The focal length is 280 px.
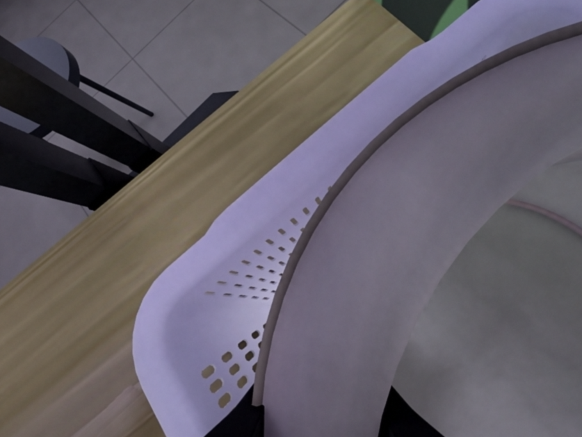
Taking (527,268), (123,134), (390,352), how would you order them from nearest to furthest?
(390,352)
(527,268)
(123,134)

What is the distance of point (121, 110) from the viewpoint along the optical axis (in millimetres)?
1293

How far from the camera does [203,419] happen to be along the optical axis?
0.120m

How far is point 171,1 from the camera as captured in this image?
1.358m

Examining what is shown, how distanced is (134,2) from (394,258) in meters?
1.921

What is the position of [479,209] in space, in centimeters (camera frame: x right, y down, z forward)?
(4.2, -0.2, 6.0)

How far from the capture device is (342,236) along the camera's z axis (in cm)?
6.8

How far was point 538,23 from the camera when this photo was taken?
0.402 ft

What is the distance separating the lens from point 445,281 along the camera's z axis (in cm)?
15.7

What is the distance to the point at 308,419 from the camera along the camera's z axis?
63 mm

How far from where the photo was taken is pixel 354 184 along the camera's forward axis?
0.070m

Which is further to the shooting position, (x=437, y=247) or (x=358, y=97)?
(x=358, y=97)

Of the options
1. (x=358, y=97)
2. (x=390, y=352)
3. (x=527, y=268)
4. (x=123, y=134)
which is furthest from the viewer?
(x=123, y=134)

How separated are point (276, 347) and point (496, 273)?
5.75 inches

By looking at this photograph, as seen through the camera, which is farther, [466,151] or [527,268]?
[527,268]

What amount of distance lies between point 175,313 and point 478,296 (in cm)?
16.2

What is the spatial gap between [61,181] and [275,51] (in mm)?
1041

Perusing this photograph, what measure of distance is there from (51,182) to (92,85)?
2.600 ft

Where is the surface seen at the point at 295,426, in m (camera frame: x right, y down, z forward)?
(0.001, 0.048, 0.064)

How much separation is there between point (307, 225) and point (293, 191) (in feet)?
0.185

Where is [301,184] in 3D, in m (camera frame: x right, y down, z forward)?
(0.005, -0.015, 0.126)

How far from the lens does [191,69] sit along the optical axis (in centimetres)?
124.9
